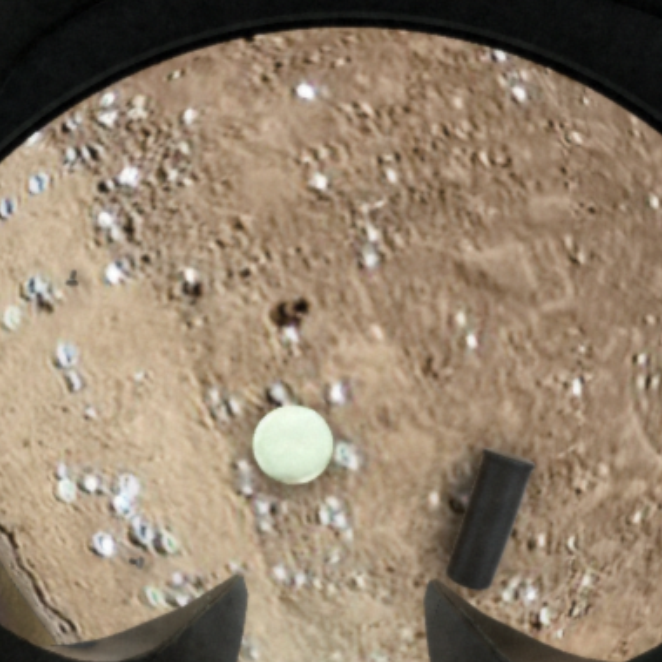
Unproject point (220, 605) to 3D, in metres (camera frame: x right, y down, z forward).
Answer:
(-0.028, 0.066, 0.105)

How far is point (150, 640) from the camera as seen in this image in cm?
7.3

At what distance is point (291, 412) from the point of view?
20.9 cm

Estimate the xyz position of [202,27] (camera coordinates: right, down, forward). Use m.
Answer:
(-0.004, -0.011, 0.014)

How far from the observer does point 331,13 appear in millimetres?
15

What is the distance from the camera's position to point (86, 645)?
0.208 ft

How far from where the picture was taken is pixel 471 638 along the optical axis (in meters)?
0.083

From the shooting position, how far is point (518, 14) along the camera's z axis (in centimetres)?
1.4

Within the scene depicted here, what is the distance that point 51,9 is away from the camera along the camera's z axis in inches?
0.61

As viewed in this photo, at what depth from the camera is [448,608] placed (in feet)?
0.334

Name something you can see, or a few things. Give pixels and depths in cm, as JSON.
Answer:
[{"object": "round pale green disk", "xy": [281, 448], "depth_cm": 20.8}, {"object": "dark cylinder", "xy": [492, 511], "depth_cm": 19.1}]
